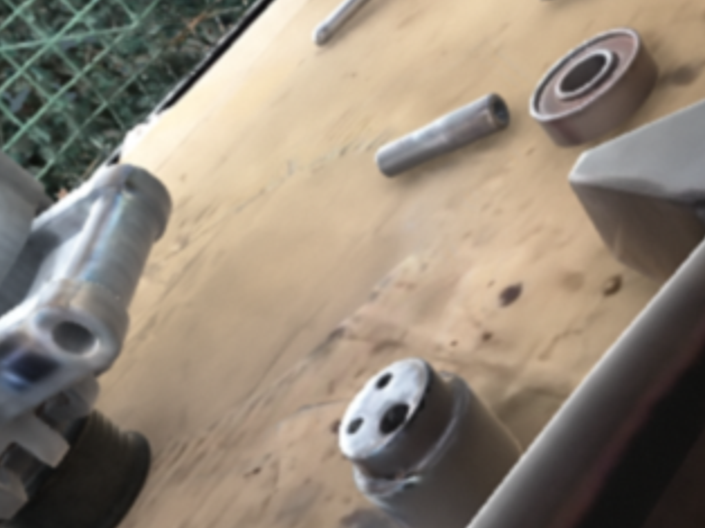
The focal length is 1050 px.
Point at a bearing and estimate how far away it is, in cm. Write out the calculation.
Position in the image: (609, 84)
Opposite edges: (539, 125), (649, 51)
Apparent span = sqrt((649 - 539)^2 + (125 - 51)^2) = 133 px
Actual span: about 3.9 cm
Depth = focal length * actual span / apparent span = 1050 * 3.9 / 133 = 30.8 cm
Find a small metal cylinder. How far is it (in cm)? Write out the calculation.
Position in the image: (468, 122)
Opposite edges: (379, 170), (507, 106)
Apparent span = sqrt((507 - 379)^2 + (170 - 106)^2) = 143 px
Actual span: about 5.3 cm
Depth = focal length * actual span / apparent span = 1050 * 5.3 / 143 = 38.9 cm
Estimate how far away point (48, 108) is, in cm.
74.7
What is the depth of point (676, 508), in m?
0.16
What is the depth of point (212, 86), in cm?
65.1
